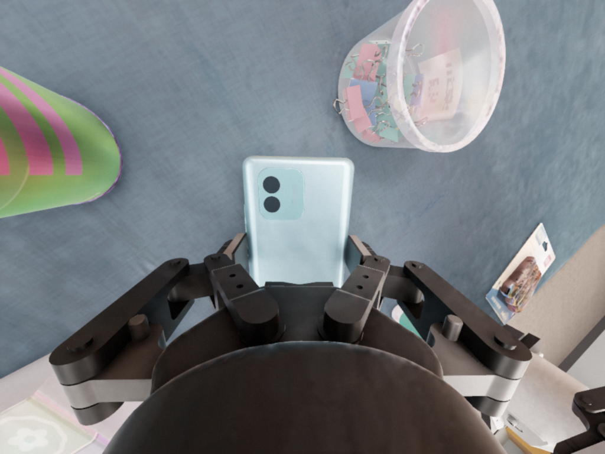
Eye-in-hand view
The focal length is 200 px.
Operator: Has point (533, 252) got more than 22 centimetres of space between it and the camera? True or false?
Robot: True
